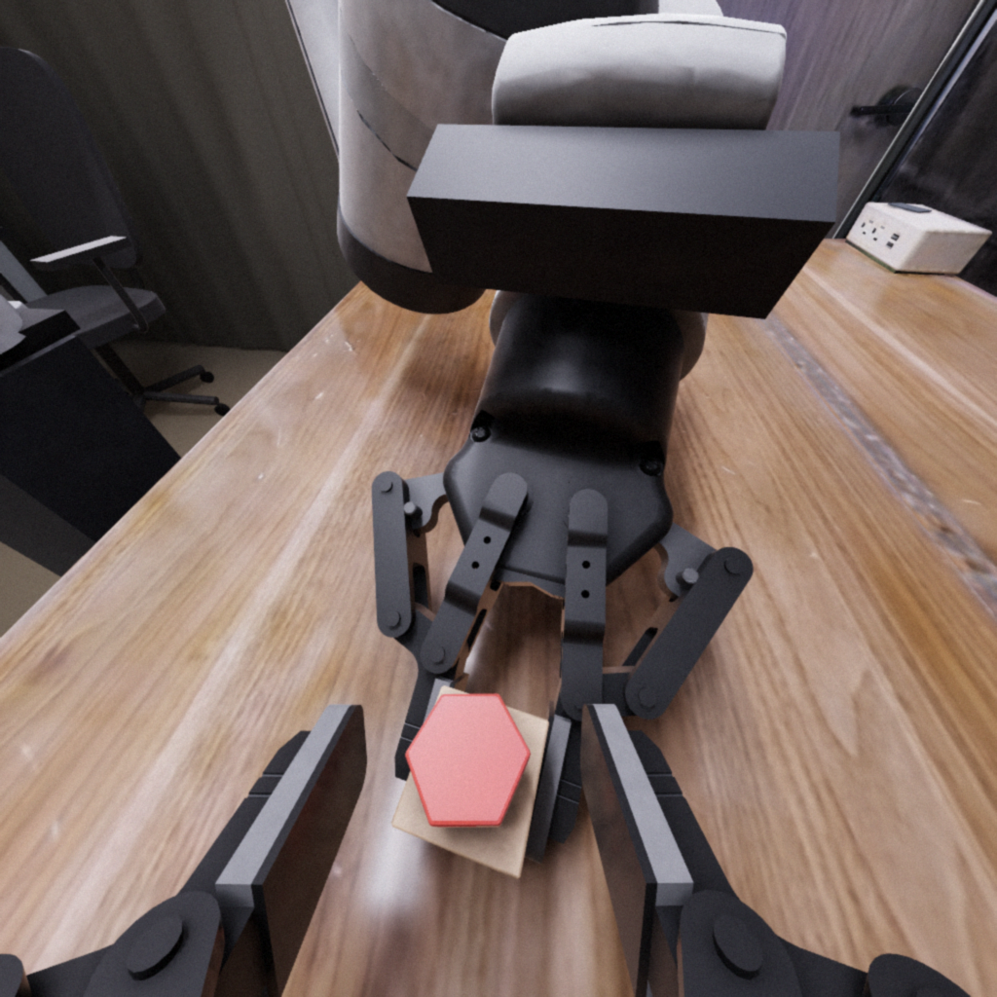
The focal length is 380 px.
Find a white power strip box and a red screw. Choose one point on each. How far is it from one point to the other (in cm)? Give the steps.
White power strip box: at (912, 244), depth ≈ 44.7 cm
Red screw: at (484, 754), depth ≈ 7.8 cm
Offset in the image plane ≈ 60.6 cm
Depth offset = 44.7 - 7.8 = 36.9 cm
Distance = √(offset in the image plane² + depth offset²) = √(60.6² + 36.9²) = 71.0 cm
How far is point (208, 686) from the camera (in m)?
0.159
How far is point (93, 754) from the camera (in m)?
0.144
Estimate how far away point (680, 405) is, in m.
0.290
